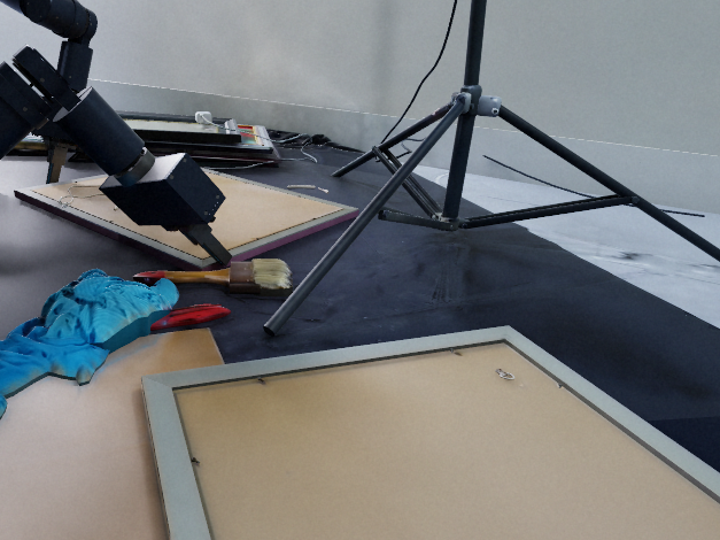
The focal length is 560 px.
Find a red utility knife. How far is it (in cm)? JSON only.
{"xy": [171, 321], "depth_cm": 61.7}
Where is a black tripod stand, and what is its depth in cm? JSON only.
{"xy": [469, 102], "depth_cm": 83.2}
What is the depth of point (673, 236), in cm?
103.5
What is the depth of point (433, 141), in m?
0.778
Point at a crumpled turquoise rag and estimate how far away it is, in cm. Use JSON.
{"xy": [114, 323], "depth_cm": 56.5}
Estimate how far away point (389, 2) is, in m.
1.425
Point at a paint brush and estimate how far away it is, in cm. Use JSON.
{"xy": [266, 275], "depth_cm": 71.5}
